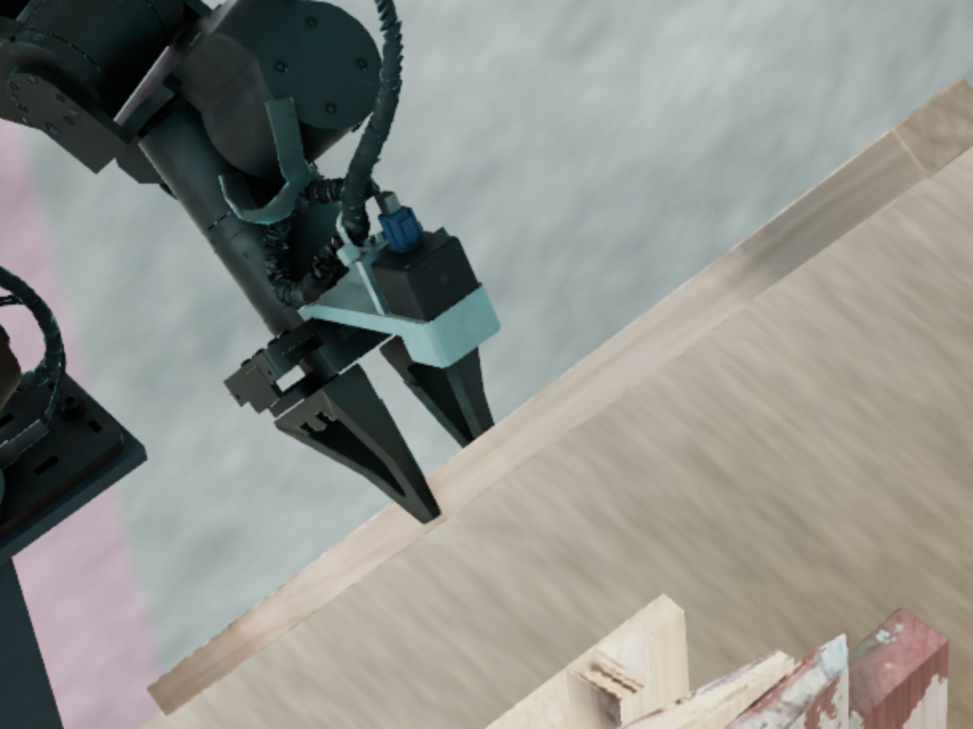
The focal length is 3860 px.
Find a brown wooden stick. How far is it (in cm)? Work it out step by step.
Location: (562, 402)
Edge pixels: (553, 379), (584, 422)
Span in pixels = √((584 − 553)² + (422 − 379)²) = 53 px
Real span ≈ 2.0 cm
Distance from the camera = focal length × real span ÷ span in pixels = 3860 × 2.0 ÷ 53 = 145.7 cm
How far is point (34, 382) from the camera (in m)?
2.047
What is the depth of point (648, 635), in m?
2.284
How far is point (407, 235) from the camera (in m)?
1.552
